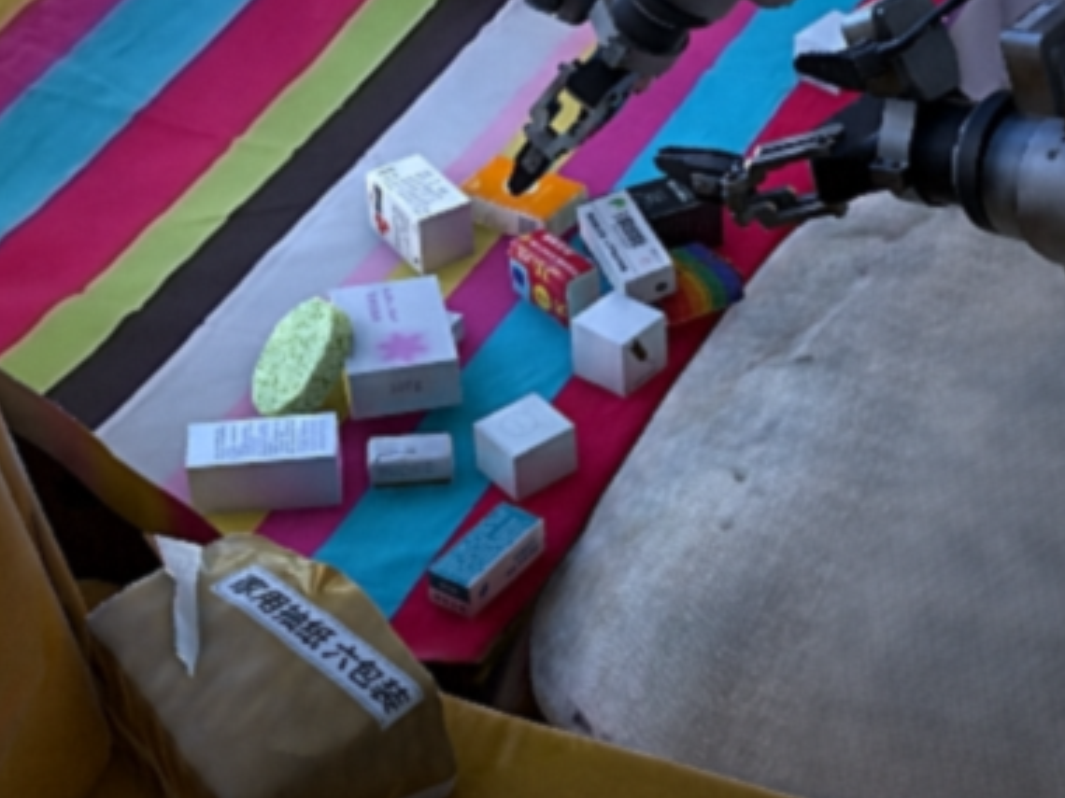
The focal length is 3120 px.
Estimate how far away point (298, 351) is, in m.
1.853
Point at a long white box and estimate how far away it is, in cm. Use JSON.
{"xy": [295, 452], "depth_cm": 178.9}
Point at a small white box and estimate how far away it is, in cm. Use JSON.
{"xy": [525, 449], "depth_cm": 179.7}
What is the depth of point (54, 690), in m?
1.548
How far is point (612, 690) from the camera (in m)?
1.703
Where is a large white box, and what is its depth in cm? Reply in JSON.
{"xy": [413, 334], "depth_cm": 186.1}
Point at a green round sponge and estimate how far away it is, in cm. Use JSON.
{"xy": [278, 390], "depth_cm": 184.9}
